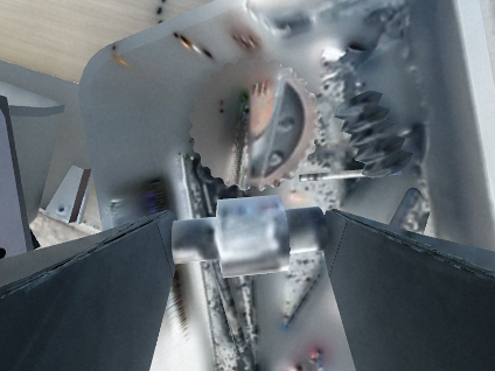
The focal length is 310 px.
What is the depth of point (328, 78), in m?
0.192
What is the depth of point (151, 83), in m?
0.212
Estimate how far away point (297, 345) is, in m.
0.201
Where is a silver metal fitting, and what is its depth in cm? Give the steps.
Pixel: (271, 231)
Edge pixels: (171, 243), (327, 228)
Size in the image = √((327 − 171)² + (243 − 228)²) = 157 px
Real size ≈ 4.3 cm
Depth = focal length × real size ÷ size in the image = 310 × 4.3 ÷ 157 = 8.5 cm
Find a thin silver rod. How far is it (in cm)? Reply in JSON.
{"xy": [358, 173], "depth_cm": 18.5}
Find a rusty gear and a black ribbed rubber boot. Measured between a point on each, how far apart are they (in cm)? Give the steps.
Rusty gear: pixel (259, 142), depth ≈ 19.1 cm
Black ribbed rubber boot: pixel (368, 112), depth ≈ 16.3 cm
Difference in the image plane ≈ 5.9 cm
Depth difference = 19.1 − 16.3 = 2.8 cm
Distance = √(difference in the image plane² + depth difference²) = √(5.9² + 2.8²) = 6.5 cm
